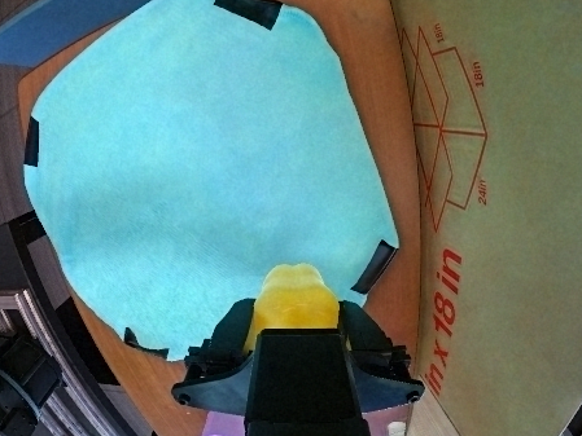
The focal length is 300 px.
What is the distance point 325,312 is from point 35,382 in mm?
379

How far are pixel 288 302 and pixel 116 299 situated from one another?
19.3 cm

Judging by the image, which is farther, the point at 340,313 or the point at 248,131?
the point at 248,131

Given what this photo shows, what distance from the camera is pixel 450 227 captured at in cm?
18.0

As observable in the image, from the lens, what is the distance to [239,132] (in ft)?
0.64

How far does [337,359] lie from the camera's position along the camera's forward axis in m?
0.08

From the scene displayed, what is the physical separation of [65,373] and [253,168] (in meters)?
0.39

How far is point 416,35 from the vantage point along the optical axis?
159 mm

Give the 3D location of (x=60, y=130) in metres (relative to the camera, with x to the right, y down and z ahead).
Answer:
(-0.195, -0.077, 0.191)

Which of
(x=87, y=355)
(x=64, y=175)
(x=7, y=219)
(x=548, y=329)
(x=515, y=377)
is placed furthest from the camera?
(x=7, y=219)

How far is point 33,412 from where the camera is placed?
0.20 metres

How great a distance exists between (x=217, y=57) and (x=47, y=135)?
0.17 m

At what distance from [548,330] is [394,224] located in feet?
0.45

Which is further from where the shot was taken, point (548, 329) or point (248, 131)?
point (248, 131)

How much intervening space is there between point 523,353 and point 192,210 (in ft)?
0.77

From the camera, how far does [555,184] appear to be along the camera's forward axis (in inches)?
3.47

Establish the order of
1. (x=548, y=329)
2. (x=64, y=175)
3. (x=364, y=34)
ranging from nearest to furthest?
(x=548, y=329), (x=364, y=34), (x=64, y=175)

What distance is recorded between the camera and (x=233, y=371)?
93 mm

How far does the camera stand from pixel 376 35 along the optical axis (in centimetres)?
17.6

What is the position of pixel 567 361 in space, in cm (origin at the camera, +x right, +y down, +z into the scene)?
(12.6, 6.4, 8.1)

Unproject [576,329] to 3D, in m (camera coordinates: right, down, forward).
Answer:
(0.123, 0.046, 0.078)

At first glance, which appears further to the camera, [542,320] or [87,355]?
[87,355]

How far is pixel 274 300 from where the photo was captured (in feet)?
0.45
